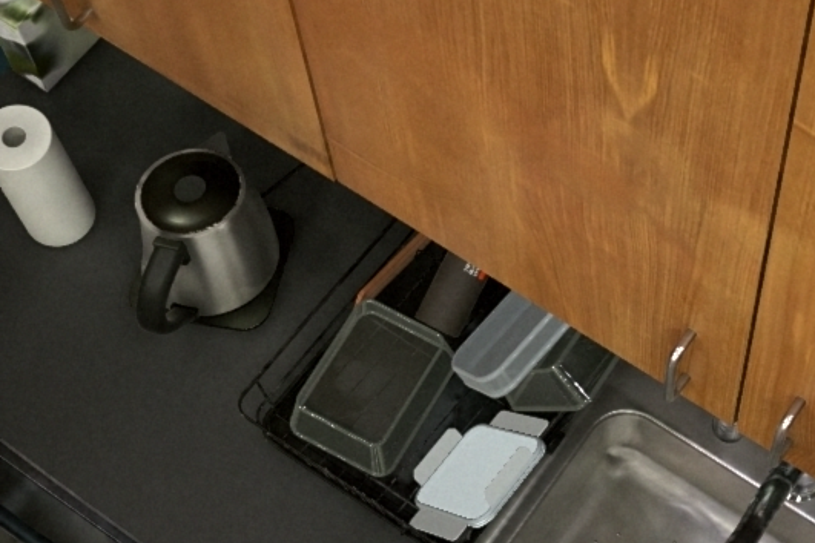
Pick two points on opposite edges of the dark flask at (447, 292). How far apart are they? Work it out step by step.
True size ≈ 5.6 cm
Edges: (431, 284), (474, 306)
Apparent size = √((474 − 431)² + (306 − 284)²) = 48 px
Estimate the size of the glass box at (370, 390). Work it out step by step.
True size ≈ 17.8 cm
Edges: (332, 453), (414, 320)
Apparent size = √((414 − 332)² + (453 − 320)²) = 156 px
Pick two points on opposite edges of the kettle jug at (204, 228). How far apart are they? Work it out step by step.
True size ≈ 15.2 cm
Edges: (143, 249), (266, 208)
Apparent size = √((266 − 143)² + (249 − 208)²) = 130 px
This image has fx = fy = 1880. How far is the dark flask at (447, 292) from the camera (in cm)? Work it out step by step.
Distance from the camera = focal length × true size ÷ apparent size = 1880 × 5.6 ÷ 48 = 219.3 cm
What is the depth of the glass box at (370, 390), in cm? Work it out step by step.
Distance from the camera = focal length × true size ÷ apparent size = 1880 × 17.8 ÷ 156 = 214.5 cm
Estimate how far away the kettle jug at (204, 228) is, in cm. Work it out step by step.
Distance from the camera = focal length × true size ÷ apparent size = 1880 × 15.2 ÷ 130 = 219.8 cm
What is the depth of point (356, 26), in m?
1.515
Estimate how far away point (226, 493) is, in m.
2.203
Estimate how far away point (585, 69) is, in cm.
133.6
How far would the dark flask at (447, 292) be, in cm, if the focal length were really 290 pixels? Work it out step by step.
Distance from the camera = focal length × true size ÷ apparent size = 290 × 5.6 ÷ 48 = 33.8 cm
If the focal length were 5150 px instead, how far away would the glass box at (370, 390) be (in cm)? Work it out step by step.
Distance from the camera = focal length × true size ÷ apparent size = 5150 × 17.8 ÷ 156 = 587.6 cm
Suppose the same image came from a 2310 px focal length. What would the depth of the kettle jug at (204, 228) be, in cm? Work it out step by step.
Distance from the camera = focal length × true size ÷ apparent size = 2310 × 15.2 ÷ 130 = 270.1 cm
